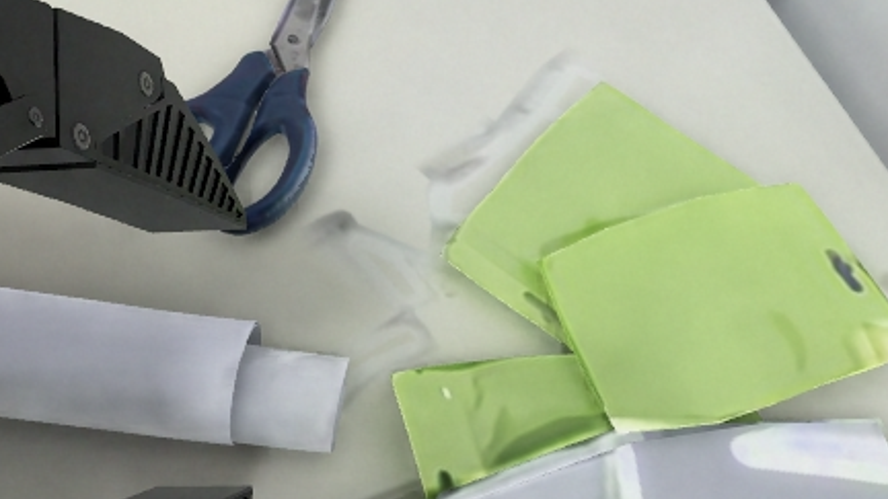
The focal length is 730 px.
the blue handled scissors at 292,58 forward separation from the fingertips along the gripper's axis ... 16.9 cm
the short white paper roll horizontal side vs hand ... Left
left-right and up-down from the tool axis to the surface at 590,442 ... 11.2 cm to the right / 3.7 cm down
the surface at 527,216 sideways distance from gripper ... 8.4 cm to the right
